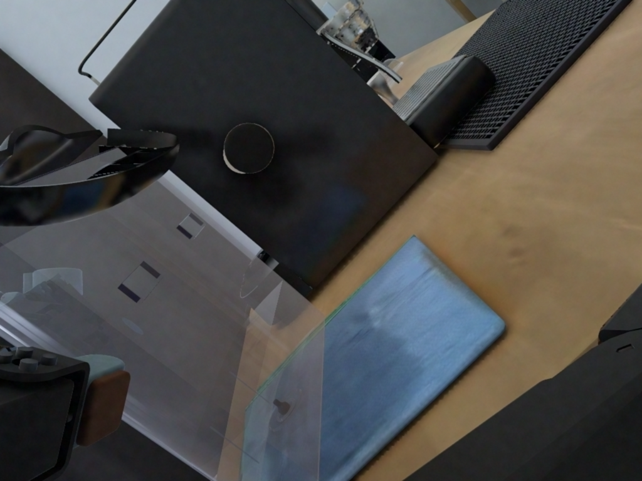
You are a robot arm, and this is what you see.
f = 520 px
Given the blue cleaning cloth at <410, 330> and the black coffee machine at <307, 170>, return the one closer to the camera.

Pretty sure it's the blue cleaning cloth.

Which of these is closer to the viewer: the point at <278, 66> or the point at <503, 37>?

It's the point at <278, 66>.

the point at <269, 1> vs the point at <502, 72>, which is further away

I'd go with the point at <502, 72>.

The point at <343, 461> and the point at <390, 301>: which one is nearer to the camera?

Going with the point at <343, 461>.

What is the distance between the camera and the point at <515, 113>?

Roughly 0.413 metres from the viewpoint.

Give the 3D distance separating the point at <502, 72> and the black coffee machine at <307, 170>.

Around 0.224 metres, point to point.

